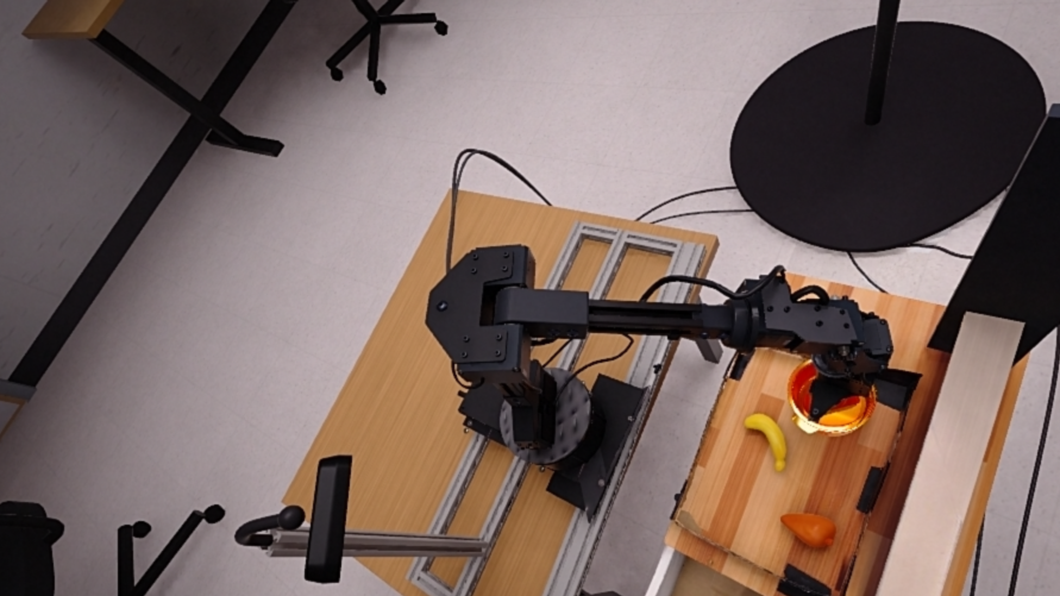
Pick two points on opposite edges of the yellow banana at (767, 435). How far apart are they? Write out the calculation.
True size ≈ 5.9 cm
Edge pixels: (754, 415), (783, 458)
Apparent size = √((783 − 754)² + (458 − 415)²) = 52 px
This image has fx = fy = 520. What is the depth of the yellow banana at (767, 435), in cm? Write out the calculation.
Depth = focal length × true size / apparent size = 520 × 5.9 / 52 = 59.0 cm
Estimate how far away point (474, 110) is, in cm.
195.9
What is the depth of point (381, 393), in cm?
91.8
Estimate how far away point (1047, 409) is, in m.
0.957
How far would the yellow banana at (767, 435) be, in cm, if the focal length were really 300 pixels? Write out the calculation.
Depth = focal length × true size / apparent size = 300 × 5.9 / 52 = 34.0 cm
